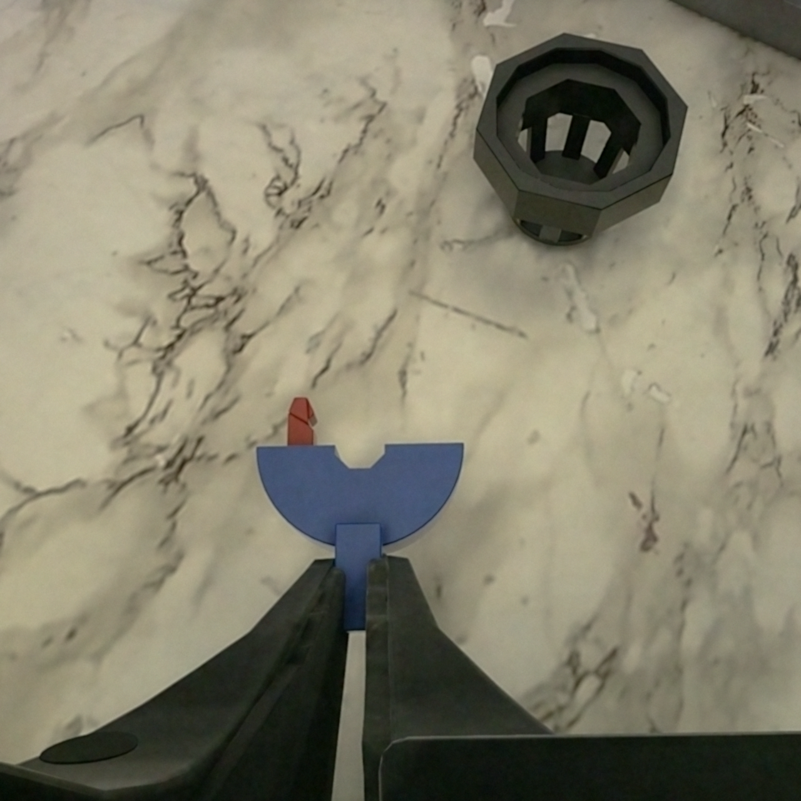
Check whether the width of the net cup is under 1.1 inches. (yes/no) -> no
